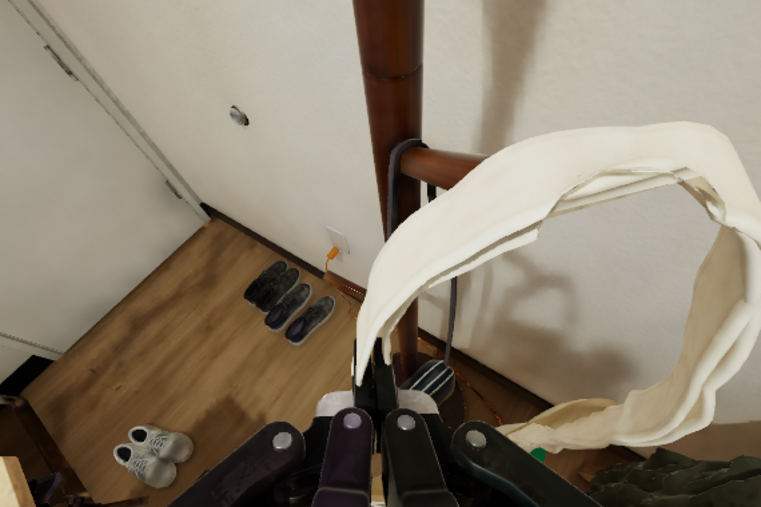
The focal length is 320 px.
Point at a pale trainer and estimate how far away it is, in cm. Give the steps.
Location: (146, 467)
Opposite edges: (114, 449), (173, 480)
Span in the image = √((173 − 114)² + (480 − 449)²) = 67 px
Actual span ≈ 25.9 cm
Depth = focal length × actual span / span in the image = 320 × 25.9 / 67 = 123.7 cm
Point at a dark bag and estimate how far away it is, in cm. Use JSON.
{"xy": [427, 379], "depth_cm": 68.4}
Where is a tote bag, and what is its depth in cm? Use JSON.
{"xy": [732, 311], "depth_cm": 5.8}
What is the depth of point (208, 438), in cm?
127.3
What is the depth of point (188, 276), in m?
1.709
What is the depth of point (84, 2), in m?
0.864
